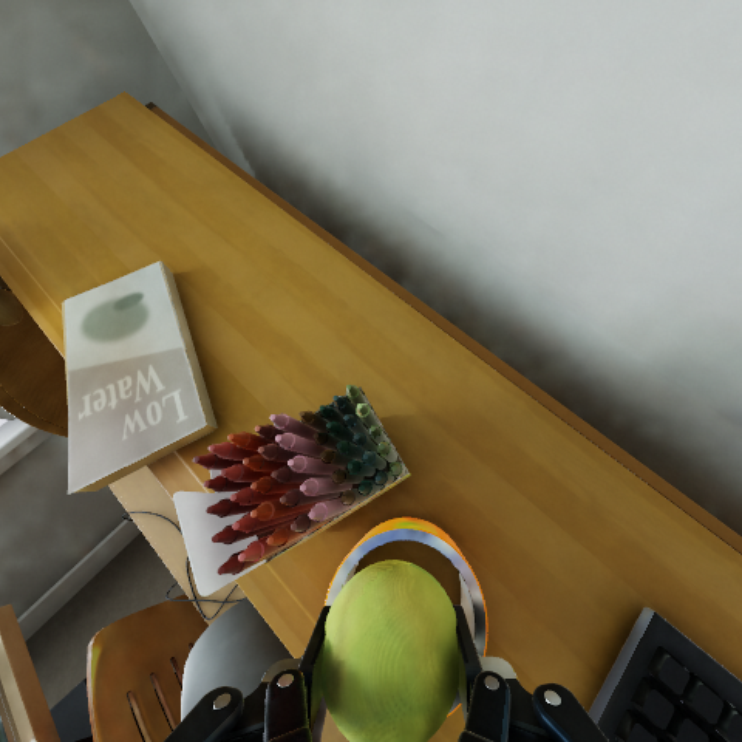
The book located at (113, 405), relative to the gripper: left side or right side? left
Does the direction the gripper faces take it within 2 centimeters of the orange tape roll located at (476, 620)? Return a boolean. false
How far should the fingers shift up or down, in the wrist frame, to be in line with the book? up: 10.6 centimeters
